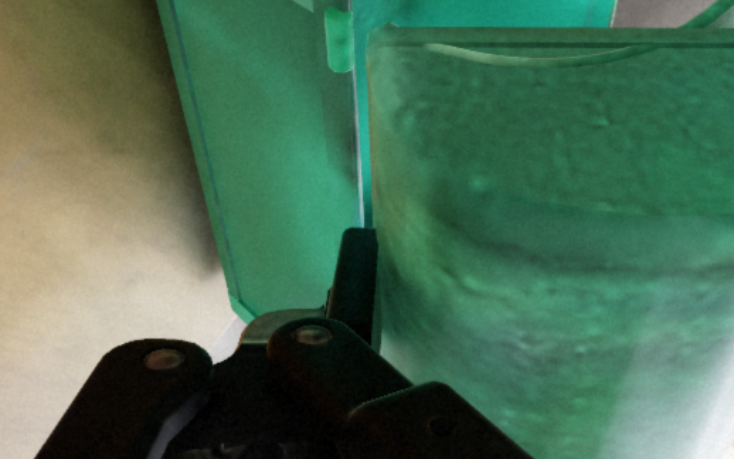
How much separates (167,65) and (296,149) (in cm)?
4.6

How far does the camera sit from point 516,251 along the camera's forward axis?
0.112 meters

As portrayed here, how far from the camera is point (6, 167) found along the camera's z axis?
18.1cm

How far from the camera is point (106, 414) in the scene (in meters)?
0.099

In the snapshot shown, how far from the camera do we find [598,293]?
114 mm

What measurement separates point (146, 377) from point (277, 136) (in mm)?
76

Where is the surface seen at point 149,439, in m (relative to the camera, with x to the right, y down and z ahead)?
(-0.024, 0.023, 0.096)

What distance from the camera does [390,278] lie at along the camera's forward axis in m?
0.144

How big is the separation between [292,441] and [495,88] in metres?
0.054

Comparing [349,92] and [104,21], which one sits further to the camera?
[104,21]

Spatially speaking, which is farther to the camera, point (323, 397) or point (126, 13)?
point (126, 13)

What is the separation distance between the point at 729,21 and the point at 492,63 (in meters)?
0.041

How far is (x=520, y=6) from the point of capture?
0.689ft

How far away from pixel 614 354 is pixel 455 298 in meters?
0.024

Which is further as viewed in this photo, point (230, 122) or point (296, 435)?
point (230, 122)

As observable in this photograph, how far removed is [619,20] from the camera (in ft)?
4.697

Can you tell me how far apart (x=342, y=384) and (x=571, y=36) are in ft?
0.197

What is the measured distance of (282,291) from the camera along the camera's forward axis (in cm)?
21.9

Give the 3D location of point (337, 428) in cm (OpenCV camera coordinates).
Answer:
(-0.3, 2.2, 9.8)

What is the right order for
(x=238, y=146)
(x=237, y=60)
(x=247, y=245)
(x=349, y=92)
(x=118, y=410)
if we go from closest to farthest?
1. (x=118, y=410)
2. (x=349, y=92)
3. (x=237, y=60)
4. (x=238, y=146)
5. (x=247, y=245)

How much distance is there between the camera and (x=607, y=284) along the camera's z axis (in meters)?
0.112

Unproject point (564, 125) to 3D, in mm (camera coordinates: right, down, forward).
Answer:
(26, -14, 113)

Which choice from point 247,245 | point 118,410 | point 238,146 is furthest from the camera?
point 247,245
